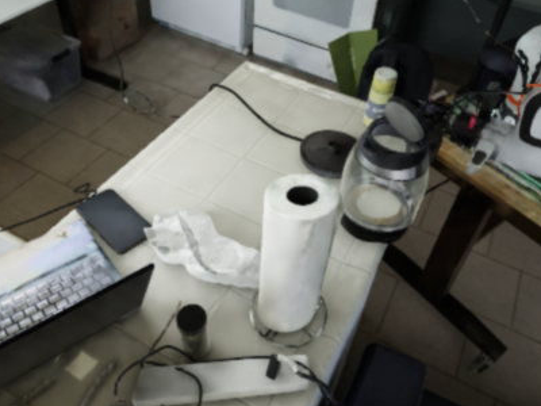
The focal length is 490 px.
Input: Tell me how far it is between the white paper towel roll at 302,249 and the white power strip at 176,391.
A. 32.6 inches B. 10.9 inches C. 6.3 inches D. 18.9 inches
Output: B
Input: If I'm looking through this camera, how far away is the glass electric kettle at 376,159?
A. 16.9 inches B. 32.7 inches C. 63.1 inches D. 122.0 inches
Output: B
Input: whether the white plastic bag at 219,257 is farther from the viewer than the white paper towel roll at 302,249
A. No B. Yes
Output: B
